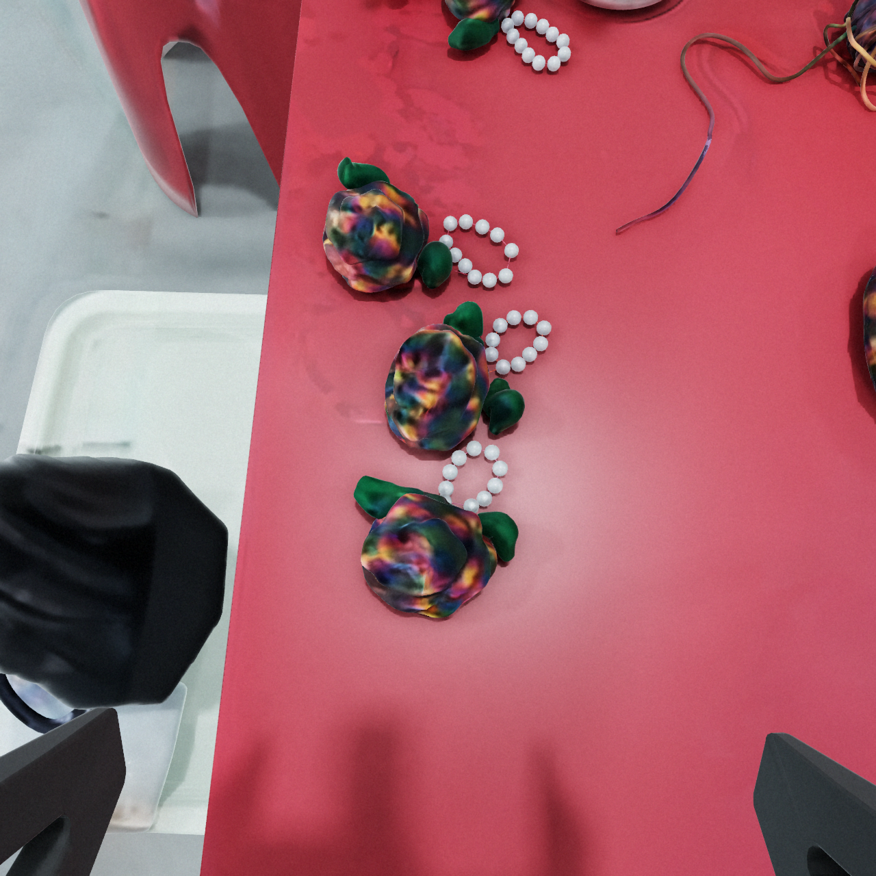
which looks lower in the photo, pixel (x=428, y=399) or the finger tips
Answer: In the photo, the finger tips appear lower than pixel (x=428, y=399).
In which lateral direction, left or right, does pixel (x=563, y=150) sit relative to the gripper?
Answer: Right, judging by the image.
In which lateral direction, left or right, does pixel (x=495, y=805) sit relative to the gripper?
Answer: Right, judging by the image.
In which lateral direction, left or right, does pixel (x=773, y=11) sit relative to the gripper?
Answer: Right, judging by the image.
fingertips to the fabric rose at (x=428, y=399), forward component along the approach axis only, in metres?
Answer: About 0.184 m, forward only.
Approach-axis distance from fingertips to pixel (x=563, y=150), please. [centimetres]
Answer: Looks like 28.2 cm.
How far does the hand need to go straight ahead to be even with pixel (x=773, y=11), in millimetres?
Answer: Something like 331 mm.
